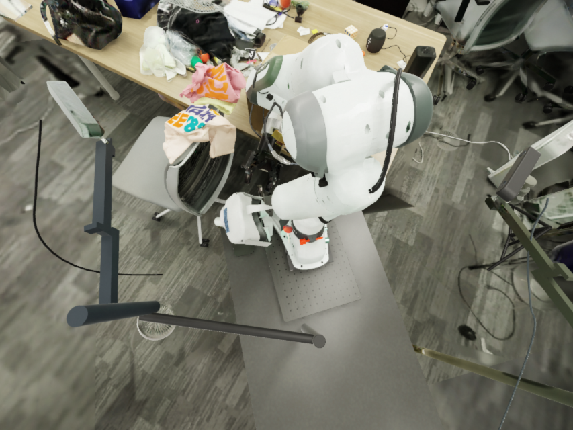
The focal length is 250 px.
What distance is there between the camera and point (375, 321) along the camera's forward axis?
37.30 inches

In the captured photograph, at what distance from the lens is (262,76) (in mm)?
554

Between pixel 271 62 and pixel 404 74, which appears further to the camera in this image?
pixel 271 62

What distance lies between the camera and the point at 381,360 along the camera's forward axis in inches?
35.63

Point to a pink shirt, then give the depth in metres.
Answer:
(229, 78), 0.848 metres

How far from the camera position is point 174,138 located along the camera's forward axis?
81.0 centimetres

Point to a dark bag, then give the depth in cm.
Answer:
(105, 21), 129.7 cm

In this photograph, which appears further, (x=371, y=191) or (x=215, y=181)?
(x=215, y=181)

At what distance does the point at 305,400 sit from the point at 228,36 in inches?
68.30

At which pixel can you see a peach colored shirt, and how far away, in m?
[179,128], 0.796 m

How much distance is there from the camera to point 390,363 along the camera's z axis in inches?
35.58

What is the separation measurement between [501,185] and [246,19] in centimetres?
156.3

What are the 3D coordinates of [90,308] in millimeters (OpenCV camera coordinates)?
(-339, 162, 432)

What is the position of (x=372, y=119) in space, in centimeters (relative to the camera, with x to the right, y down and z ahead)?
(11.1, -12.4, 32.6)

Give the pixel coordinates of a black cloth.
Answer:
(206, 30)

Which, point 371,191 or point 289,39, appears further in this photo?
point 289,39

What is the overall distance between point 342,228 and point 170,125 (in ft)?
2.432

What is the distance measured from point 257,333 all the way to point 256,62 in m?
1.395

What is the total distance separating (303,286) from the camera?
960 millimetres

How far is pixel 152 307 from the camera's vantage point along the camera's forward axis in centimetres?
63.8

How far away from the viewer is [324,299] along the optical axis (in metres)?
0.948
